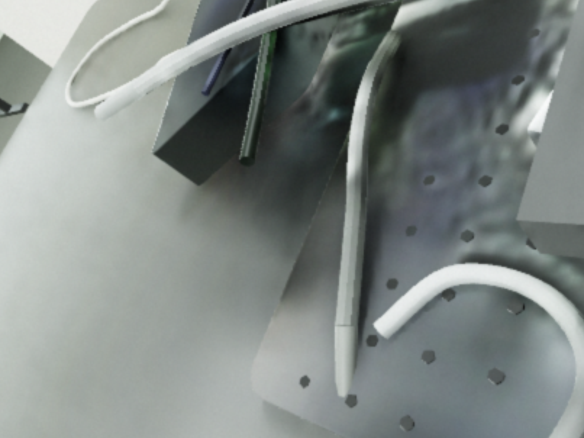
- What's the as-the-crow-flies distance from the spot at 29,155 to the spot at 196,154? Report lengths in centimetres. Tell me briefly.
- ~44.1 centimeters
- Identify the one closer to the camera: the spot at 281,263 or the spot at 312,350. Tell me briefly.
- The spot at 312,350 is closest.
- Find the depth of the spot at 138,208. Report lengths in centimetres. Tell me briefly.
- Maybe 43.0 centimeters.
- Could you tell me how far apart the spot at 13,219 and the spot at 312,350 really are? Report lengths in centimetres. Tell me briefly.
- roughly 51.6 centimeters
